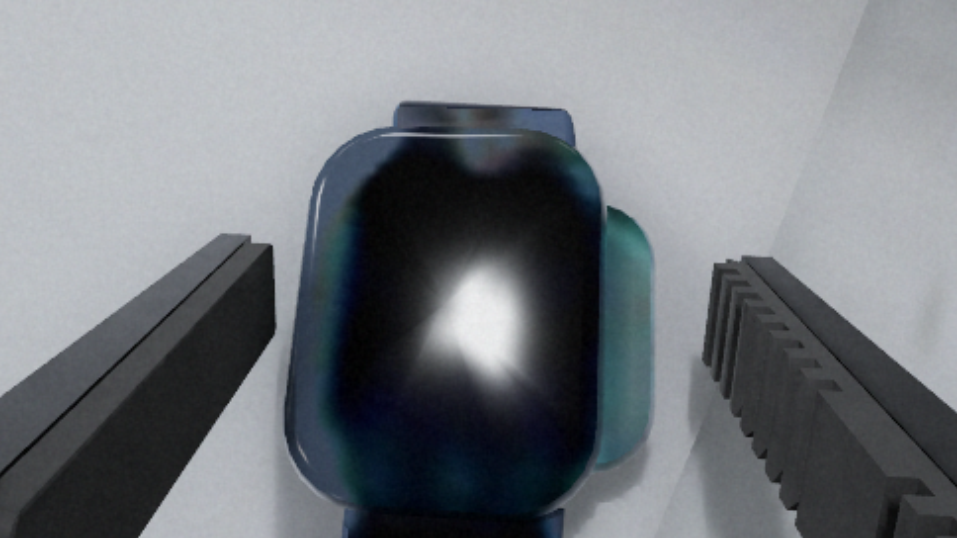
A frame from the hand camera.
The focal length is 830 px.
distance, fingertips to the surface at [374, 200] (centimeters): 1.9
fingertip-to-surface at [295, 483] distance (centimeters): 4.1
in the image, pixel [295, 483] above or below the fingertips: below
